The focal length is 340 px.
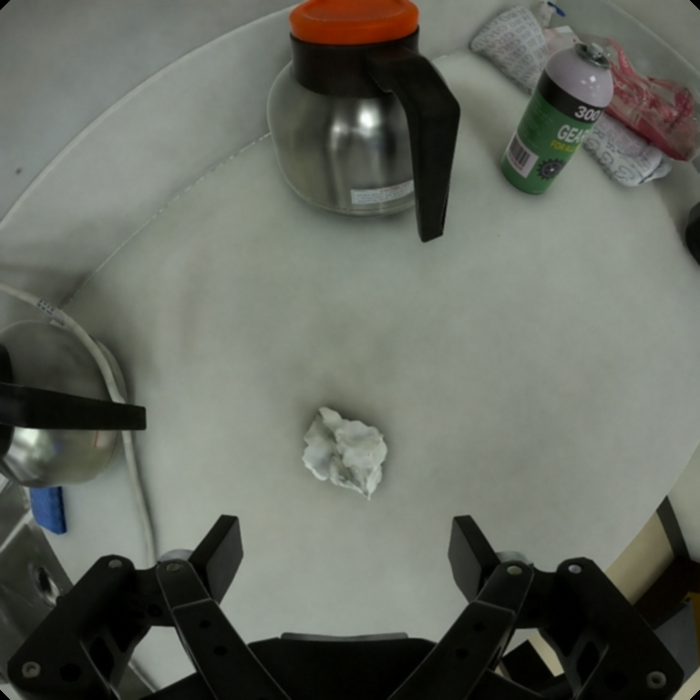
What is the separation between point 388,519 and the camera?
25.9cm

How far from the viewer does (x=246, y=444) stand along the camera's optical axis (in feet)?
0.91

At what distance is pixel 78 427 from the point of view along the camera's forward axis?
0.18 metres

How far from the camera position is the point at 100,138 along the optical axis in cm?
20.0

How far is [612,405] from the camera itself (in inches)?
10.29

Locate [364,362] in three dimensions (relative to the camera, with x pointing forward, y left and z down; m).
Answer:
(0.284, -0.012, 0.010)

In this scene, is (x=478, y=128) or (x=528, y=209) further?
(x=478, y=128)

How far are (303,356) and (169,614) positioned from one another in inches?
9.13

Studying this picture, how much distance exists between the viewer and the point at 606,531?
23.8cm

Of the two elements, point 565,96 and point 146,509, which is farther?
point 146,509

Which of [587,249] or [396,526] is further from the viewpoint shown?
[587,249]

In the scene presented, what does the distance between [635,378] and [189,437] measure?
17.85 inches

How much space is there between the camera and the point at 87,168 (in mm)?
214

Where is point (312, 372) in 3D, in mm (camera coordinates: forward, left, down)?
(285, 32, 19)

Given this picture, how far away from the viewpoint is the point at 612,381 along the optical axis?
10.45 inches

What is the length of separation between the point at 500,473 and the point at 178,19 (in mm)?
484

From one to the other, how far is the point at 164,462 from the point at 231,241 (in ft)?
0.75

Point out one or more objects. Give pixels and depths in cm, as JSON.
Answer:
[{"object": "white cord", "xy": [108, 377], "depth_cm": 24.6}, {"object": "steel coffee pot", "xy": [370, 156], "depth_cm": 21.7}, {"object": "crumpled white paper", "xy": [359, 451], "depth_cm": 21.2}, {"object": "printed white paper wrap", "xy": [504, 42], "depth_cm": 31.0}, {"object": "blue sponge", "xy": [49, 500], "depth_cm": 25.3}, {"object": "spray can", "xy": [571, 108], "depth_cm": 17.9}]
